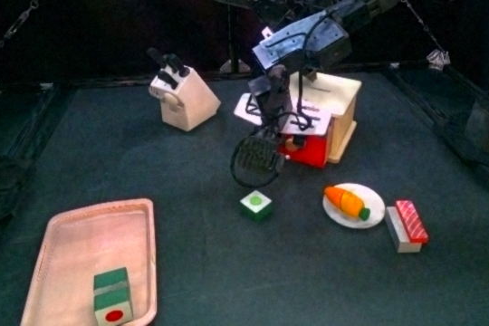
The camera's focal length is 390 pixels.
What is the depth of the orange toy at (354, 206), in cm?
56.7
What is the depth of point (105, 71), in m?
0.981
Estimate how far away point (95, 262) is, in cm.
53.8
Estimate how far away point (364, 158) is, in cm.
76.6
